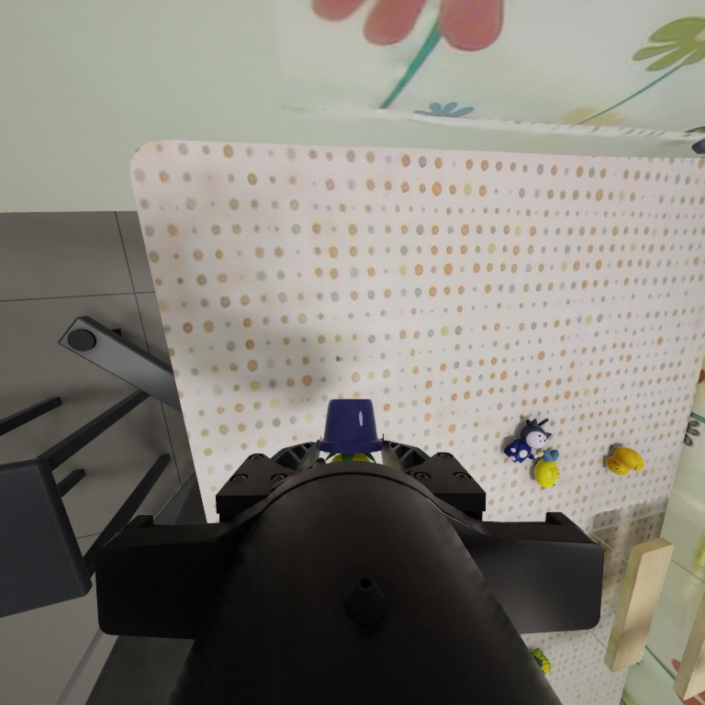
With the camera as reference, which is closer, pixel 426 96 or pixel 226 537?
pixel 226 537

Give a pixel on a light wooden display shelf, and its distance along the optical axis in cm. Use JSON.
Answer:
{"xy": [625, 637], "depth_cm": 36.1}

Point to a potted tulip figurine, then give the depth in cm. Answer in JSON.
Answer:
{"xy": [362, 438], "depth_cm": 15.7}

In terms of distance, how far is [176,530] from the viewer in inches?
3.16

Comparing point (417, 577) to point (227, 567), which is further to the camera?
point (227, 567)

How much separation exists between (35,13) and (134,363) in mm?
772

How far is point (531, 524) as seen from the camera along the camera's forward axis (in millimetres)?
83

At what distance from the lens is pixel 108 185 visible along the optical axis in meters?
0.351

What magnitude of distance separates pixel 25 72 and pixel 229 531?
297 millimetres

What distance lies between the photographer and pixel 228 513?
92mm

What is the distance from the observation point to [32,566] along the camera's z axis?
0.503m

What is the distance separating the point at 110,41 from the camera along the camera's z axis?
0.155m

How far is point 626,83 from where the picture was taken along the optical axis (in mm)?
214

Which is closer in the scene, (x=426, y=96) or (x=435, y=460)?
(x=435, y=460)

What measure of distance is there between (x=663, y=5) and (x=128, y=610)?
1.179ft

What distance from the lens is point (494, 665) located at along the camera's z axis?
34 millimetres

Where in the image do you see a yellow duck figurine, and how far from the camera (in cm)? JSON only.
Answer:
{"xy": [615, 464], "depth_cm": 35.2}

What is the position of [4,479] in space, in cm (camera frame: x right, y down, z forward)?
(-58.7, 21.4, 46.3)

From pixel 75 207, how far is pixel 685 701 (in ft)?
3.996

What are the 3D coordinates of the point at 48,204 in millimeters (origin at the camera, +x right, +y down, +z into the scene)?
(-443, -216, 401)
